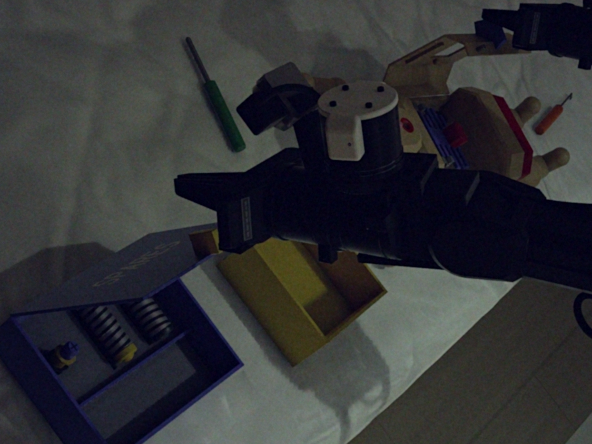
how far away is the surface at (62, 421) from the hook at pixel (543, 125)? Best guess: 0.98 metres.
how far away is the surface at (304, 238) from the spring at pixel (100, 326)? Best guess: 0.27 metres.
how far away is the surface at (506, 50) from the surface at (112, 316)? Best guess: 0.62 metres.
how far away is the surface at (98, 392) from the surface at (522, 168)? Best guess: 0.71 metres.
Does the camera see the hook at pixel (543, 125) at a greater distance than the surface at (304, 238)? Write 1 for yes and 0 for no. 1
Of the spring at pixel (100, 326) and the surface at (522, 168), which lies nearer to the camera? Closer: the spring at pixel (100, 326)
